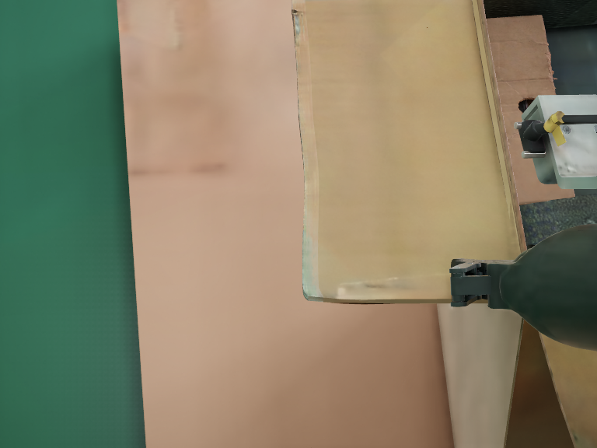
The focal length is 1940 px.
Looking at pixel x=383, y=14 and pixel x=12, y=234, the camera sits closer to pixel x=383, y=14.
Looking at pixel x=45, y=90 and pixel x=337, y=79, the camera sits closer to pixel x=337, y=79.
Pixel x=135, y=122 is at a depth of 2.06 meters.
The photo places pixel x=109, y=357 at a depth of 2.06 meters.
Along the camera's viewing axis, pixel x=75, y=296 is 2.10 meters out.
Measured point to point, pixel x=337, y=79 and pixel x=135, y=122 are 0.73 meters apart.
The distance from pixel x=383, y=14 to pixel x=45, y=90 is 0.94 meters.
